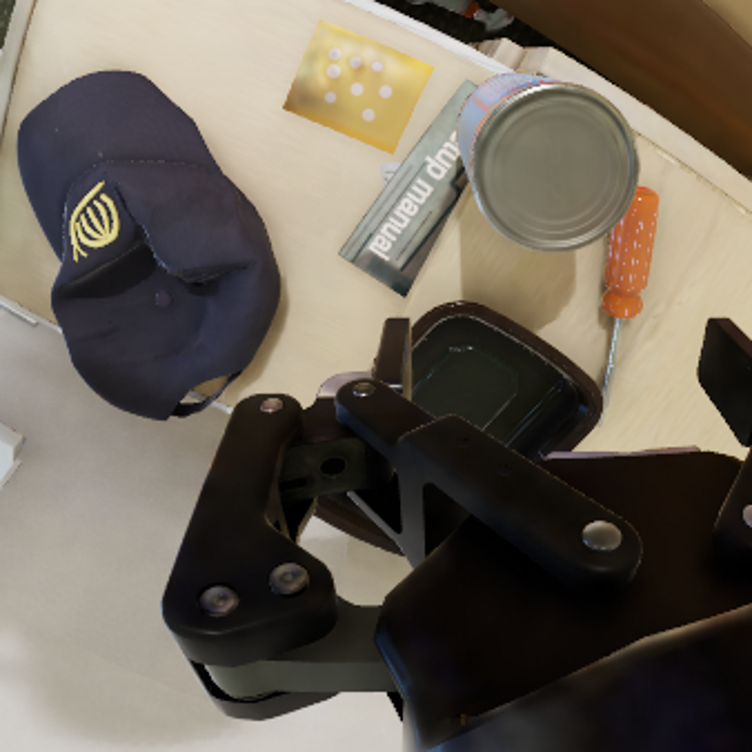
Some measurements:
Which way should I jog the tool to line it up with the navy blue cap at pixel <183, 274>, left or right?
Left.
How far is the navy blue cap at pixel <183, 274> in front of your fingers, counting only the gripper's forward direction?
179 mm.
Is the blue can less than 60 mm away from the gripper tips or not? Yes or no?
No.
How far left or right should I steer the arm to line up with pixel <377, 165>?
82 mm left.
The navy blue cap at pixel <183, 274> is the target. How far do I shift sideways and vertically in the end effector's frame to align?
213 mm left, 49 mm down.
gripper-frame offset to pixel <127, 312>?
281 mm left, 87 mm down, 199 mm forward.
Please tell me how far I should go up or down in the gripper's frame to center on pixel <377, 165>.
13 mm up.
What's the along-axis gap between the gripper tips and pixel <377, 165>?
227 mm.
